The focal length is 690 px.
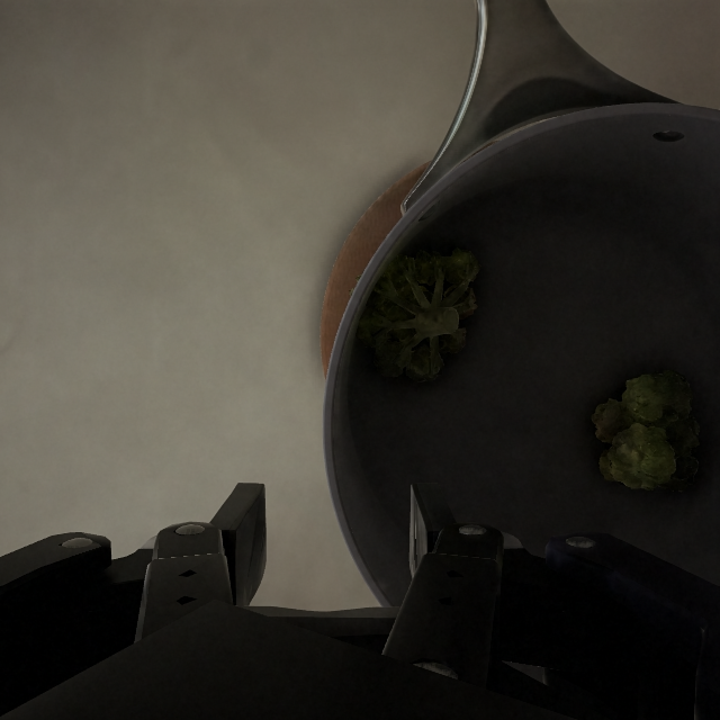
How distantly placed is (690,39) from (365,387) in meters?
0.223

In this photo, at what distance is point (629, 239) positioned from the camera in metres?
0.314

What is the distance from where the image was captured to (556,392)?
0.321 metres

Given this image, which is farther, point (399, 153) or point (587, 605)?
point (399, 153)

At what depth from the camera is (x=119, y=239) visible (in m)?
0.331

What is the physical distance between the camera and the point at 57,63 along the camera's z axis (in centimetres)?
32.4

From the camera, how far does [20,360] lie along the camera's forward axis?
1.104ft

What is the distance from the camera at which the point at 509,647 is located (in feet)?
0.396

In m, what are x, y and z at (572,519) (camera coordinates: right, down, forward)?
(0.101, 0.076, 0.326)

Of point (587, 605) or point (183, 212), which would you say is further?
point (183, 212)

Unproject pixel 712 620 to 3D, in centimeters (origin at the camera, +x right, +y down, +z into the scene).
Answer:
(4.7, 3.5, 9.1)

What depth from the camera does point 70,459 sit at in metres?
0.341

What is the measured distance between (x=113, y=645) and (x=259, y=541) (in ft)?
0.146

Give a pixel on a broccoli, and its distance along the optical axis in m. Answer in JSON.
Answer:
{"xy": [413, 321], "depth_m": 0.295}

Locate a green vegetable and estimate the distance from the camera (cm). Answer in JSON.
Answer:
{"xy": [617, 422], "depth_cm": 30.5}

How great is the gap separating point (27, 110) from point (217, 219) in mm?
103

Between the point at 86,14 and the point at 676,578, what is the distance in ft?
1.121

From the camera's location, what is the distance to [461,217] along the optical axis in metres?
0.306
